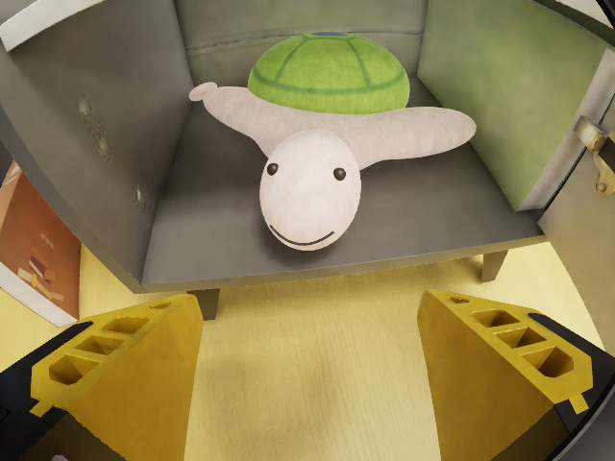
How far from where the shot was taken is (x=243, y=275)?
0.700 feet

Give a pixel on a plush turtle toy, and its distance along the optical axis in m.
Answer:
[347, 107], 0.230 m

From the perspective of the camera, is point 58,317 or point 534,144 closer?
point 534,144

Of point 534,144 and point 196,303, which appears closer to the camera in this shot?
point 196,303

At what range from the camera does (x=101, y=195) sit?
0.168m

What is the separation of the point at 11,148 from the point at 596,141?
0.347 m

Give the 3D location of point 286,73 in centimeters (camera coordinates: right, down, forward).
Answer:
(-1.7, -13.1, 23.1)

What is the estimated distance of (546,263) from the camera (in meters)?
0.350

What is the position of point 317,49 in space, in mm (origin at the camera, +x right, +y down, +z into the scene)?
(9, -154, 229)

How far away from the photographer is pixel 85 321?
6.6 cm

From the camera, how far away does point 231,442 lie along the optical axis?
0.250 m

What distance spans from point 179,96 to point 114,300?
0.908 feet

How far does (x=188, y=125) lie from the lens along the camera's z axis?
1.103 ft

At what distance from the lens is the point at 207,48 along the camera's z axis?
338mm

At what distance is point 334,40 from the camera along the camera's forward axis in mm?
235

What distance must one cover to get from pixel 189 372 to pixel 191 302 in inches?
0.90

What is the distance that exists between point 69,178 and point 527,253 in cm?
51.1

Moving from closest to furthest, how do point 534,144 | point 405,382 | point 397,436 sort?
point 534,144 → point 397,436 → point 405,382
